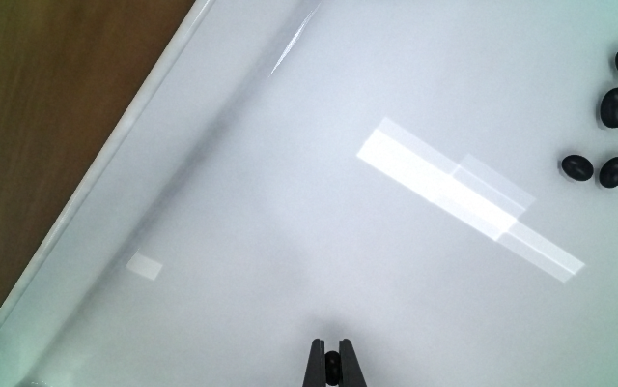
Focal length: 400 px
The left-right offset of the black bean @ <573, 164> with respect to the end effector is 6cm to the right.
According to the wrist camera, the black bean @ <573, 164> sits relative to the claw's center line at 5cm up.
